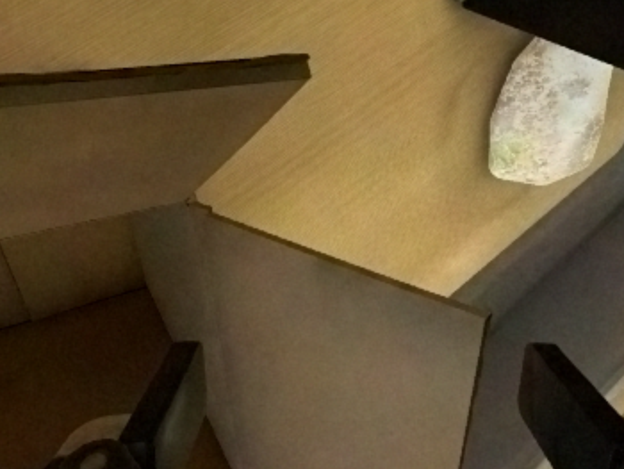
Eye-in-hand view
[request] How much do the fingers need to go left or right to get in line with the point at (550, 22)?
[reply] 20.9 cm to the right.
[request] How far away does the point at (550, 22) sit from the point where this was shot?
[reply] 44.5 cm.
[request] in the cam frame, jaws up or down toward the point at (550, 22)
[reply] Up.
